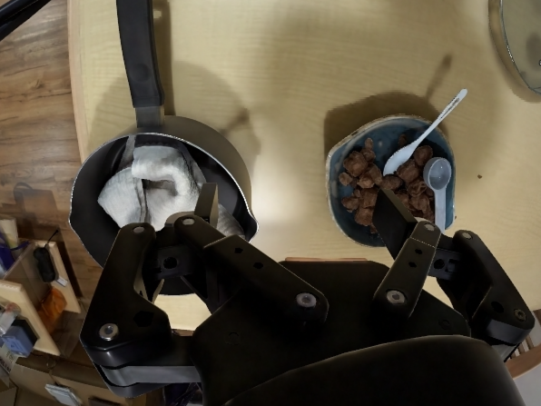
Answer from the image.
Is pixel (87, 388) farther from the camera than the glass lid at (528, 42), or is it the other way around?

pixel (87, 388)

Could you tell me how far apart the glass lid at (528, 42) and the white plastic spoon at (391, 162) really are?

269mm

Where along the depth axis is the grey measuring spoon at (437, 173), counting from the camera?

354mm

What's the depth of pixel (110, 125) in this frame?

329mm

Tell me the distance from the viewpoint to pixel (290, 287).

76mm

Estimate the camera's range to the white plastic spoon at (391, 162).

361mm

